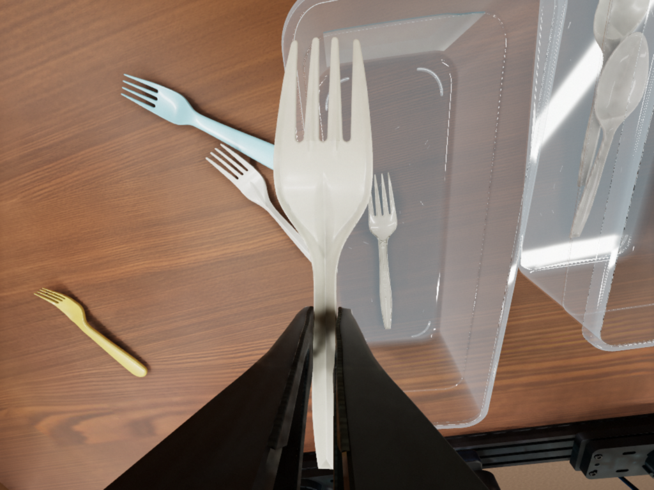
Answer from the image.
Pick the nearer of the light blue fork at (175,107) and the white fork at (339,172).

white fork

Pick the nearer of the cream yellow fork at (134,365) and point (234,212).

point (234,212)

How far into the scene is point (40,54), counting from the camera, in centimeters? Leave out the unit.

21.0

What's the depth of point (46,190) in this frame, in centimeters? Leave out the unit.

25.4

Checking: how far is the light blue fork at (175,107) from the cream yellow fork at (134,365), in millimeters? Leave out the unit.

323

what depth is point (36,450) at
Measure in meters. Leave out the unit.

0.425

